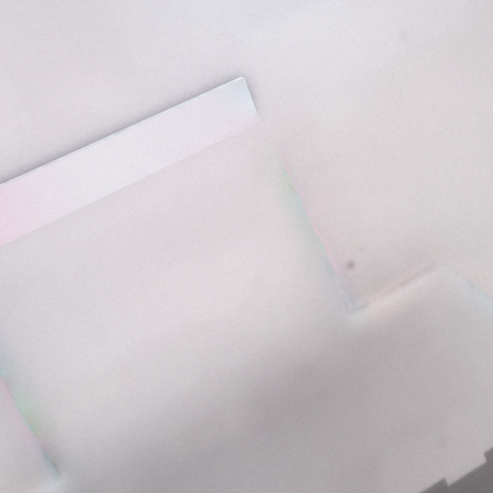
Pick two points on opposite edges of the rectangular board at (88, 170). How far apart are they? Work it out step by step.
True size: about 3.8 cm
Edges: (79, 149), (101, 197)
Size in the image = sqrt((101 - 79)^2 + (197 - 149)^2) = 53 px
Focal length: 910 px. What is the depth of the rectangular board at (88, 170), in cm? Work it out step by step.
Distance from the camera = focal length * true size / size in the image = 910 * 3.8 / 53 = 65.2 cm
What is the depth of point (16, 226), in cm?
63.8
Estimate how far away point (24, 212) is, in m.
0.637
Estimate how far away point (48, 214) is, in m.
0.645
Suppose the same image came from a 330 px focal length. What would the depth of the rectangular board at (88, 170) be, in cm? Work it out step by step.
Distance from the camera = focal length * true size / size in the image = 330 * 3.8 / 53 = 23.7 cm
